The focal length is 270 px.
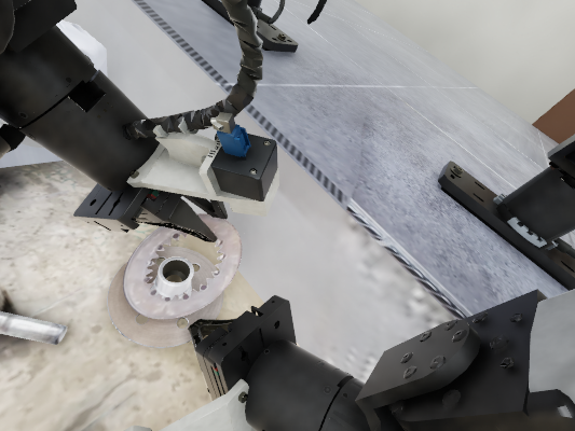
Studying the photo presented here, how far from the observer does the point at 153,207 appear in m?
0.178

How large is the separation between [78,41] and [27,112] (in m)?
0.219

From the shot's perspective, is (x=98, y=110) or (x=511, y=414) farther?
(x=98, y=110)

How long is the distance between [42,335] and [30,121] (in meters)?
0.161

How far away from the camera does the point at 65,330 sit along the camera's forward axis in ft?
0.702

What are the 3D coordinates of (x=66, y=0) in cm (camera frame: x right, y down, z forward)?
(-9.3, -9.1, 11.4)

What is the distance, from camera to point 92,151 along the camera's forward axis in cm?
15.9

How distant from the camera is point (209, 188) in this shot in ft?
0.518

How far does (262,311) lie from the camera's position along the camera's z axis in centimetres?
18.7

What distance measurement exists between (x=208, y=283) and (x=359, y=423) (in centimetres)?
16.9

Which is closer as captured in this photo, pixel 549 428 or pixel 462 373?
pixel 549 428

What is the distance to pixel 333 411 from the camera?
5.55 inches

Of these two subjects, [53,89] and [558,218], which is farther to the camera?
[558,218]

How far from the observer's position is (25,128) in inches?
5.69

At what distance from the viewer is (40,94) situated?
13.4 cm

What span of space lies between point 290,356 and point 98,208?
0.162 meters

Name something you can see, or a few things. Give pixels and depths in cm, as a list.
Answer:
- steel shaft (15, 323): 20.0 cm

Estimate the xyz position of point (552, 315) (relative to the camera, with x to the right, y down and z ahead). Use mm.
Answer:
(82, 31, 81)
